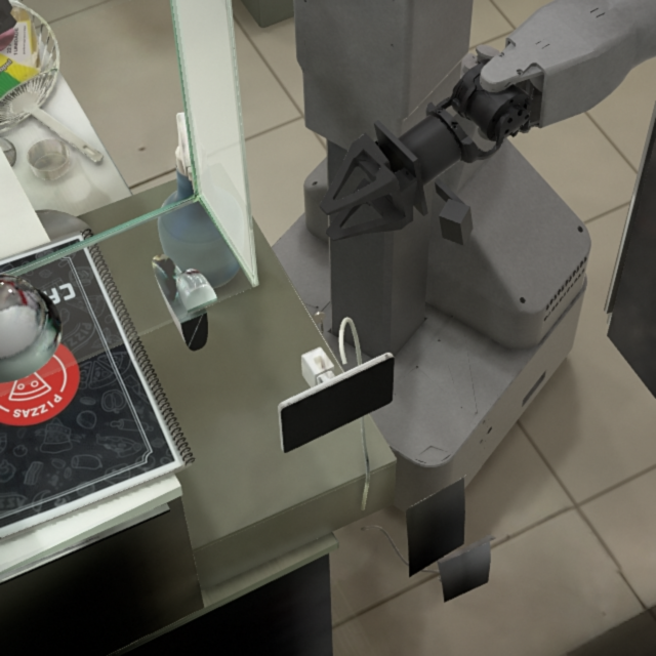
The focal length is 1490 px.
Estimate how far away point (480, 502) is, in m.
2.63
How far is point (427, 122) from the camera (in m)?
1.53
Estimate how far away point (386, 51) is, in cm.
187.5
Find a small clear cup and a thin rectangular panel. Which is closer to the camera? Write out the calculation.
Small clear cup: at (53, 166), depth ≈ 198.8 cm
Thin rectangular panel: at (310, 413), depth ≈ 140.1 cm
Depths: 140.1 < 198.8
Closer: thin rectangular panel
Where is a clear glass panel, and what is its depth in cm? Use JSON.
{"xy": [203, 245], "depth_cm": 122.2}
